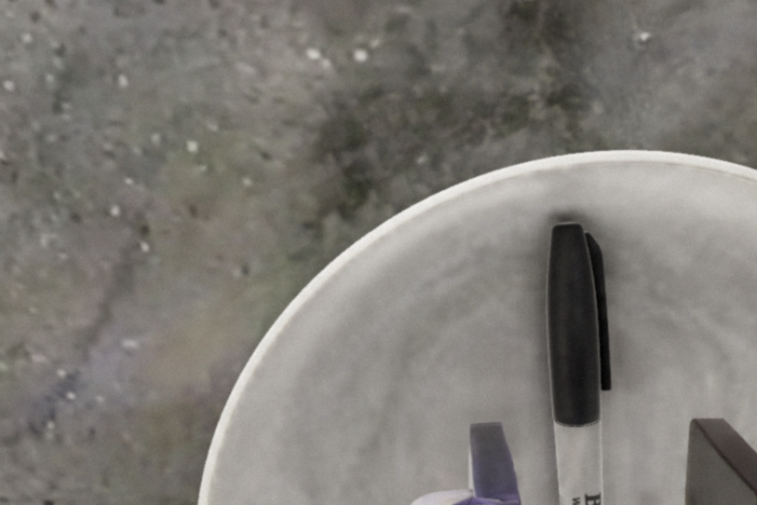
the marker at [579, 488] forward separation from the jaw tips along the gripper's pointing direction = 1.1 inches
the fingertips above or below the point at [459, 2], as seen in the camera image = Below
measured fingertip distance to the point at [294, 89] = 4.7 inches
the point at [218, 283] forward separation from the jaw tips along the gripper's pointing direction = 2.3 inches
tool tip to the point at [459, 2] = 4.6 inches
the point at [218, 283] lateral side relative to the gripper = Left
